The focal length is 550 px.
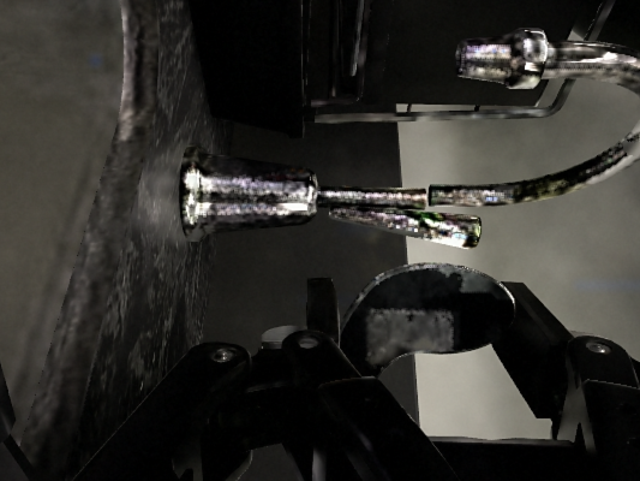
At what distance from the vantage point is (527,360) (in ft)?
0.47

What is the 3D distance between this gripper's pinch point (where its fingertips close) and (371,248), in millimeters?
125

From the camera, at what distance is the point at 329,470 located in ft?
0.32

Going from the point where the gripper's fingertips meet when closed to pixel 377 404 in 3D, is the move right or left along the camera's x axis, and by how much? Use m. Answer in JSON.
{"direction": "left", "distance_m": 0.018}

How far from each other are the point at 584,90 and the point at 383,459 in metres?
0.38

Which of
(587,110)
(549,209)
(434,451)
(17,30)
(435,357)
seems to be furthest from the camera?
(587,110)

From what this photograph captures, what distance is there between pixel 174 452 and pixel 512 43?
12.1cm

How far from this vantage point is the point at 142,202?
0.555 ft

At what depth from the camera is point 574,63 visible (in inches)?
5.57

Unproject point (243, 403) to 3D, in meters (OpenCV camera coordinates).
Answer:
(-0.016, 0.034, 0.114)

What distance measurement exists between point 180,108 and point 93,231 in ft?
0.25

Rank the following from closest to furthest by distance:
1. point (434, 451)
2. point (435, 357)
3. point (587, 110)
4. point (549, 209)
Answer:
point (434, 451), point (435, 357), point (549, 209), point (587, 110)

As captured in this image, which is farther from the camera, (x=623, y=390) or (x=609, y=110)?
(x=609, y=110)

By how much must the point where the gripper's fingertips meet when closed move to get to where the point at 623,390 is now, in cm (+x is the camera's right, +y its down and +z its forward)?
(2.7, 0.7, -7.1)

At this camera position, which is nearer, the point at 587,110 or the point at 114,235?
the point at 114,235

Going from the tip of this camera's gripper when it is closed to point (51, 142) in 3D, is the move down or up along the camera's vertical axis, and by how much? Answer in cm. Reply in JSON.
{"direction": "up", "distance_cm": 5.3}

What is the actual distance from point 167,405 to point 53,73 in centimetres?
14.0

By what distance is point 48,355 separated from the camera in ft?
0.45

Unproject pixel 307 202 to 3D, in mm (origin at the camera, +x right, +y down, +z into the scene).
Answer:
(-5, -15, 222)

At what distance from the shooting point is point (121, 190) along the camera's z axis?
0.539 ft

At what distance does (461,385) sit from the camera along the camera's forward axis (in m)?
0.27

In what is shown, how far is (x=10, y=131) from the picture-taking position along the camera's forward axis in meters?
0.18

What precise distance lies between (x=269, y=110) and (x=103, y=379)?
15.5 centimetres

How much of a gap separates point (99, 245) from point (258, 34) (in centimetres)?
11.7

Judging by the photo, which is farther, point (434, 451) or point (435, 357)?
point (435, 357)

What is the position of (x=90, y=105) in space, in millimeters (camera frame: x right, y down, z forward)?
(-78, -46, 184)

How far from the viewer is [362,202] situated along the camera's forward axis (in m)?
0.23
